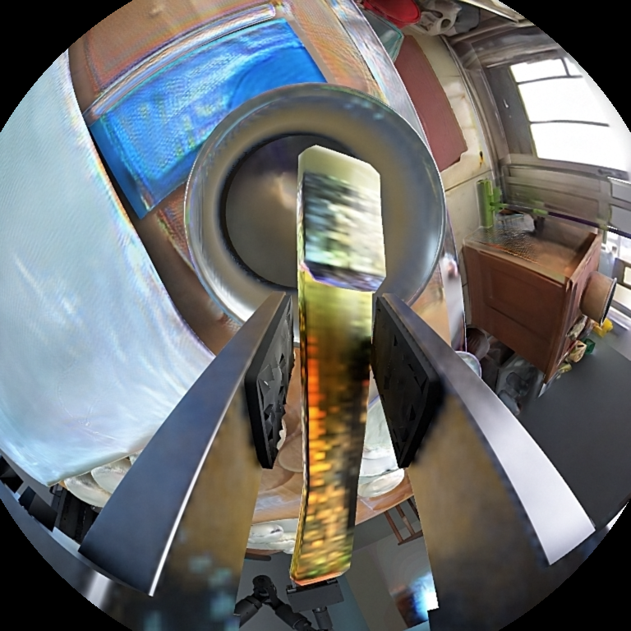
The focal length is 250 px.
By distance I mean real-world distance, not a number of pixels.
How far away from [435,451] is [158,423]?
0.763 ft

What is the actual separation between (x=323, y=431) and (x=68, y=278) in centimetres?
19.1

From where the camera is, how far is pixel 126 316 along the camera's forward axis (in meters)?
0.14

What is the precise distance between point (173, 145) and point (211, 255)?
3.96 inches

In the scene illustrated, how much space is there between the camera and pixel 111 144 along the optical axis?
0.11 metres

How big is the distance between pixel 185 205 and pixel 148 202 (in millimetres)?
92

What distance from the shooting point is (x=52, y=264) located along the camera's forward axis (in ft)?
0.34

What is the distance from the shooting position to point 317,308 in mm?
75

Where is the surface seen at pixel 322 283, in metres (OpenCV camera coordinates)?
(0.002, -0.010, 0.078)

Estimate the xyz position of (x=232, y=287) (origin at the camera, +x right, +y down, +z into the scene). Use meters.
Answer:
(-0.044, -0.014, 0.126)

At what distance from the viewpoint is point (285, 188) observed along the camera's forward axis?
0.15m

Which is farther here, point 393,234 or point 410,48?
point 410,48

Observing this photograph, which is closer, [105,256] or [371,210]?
[371,210]

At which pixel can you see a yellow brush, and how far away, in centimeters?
[326,361], 7.2 centimeters

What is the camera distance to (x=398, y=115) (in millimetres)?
91

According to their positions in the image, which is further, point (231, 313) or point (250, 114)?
point (231, 313)

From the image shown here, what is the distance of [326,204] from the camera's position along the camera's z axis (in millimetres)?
83

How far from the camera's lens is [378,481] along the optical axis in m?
0.39
